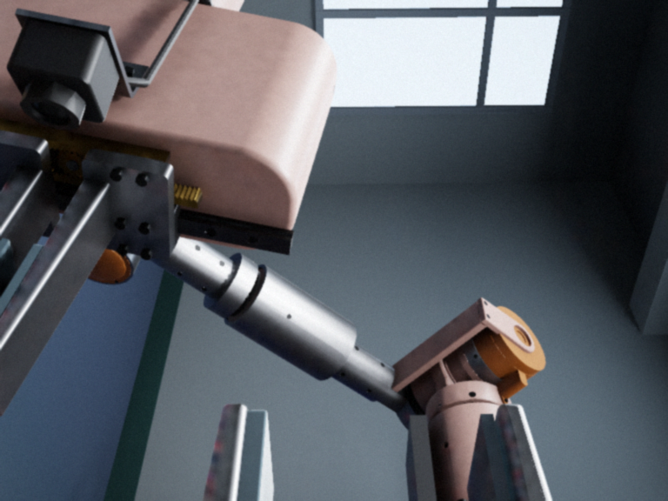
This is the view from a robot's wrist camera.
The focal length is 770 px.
- What's the distance from my viewpoint to the surface at [67, 30]? I need it in millimeters.
= 219
- What's the distance from my viewpoint to the surface at [45, 316]? I need it in millimeters.
= 217
- What's the distance from my viewpoint to the surface at [84, 247]? I need it in millimeters.
= 233
- What's the distance from my viewpoint to the surface at [60, 266]? I need it in millimeters.
= 218
- What's the distance from my viewpoint to the surface at [248, 436]? I need it in millimeters.
= 117
